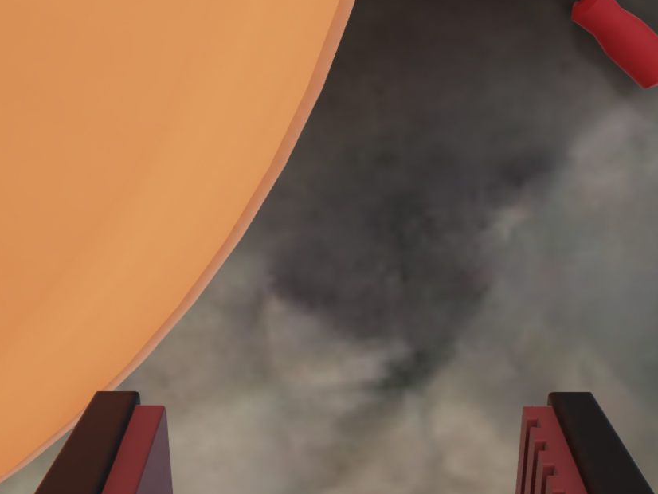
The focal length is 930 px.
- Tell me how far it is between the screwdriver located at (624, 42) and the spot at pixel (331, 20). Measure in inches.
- Around 18.4 inches.
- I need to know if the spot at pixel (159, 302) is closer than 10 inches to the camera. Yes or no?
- Yes.
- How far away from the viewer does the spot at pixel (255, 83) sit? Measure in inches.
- Around 5.0 inches.
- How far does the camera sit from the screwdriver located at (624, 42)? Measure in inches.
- Around 21.7 inches.
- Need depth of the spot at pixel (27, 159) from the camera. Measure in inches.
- Around 5.1 inches.
